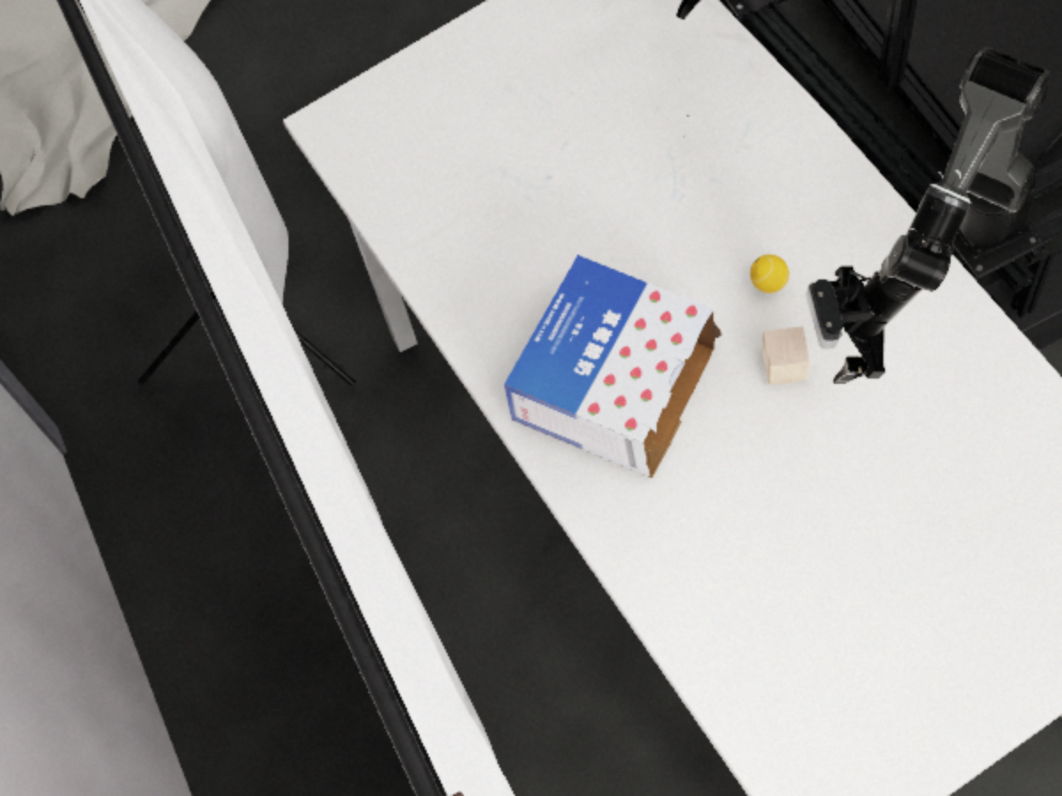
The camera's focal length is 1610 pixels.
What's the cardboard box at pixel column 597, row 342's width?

0.25m.

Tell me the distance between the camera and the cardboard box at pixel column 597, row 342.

2.24m.

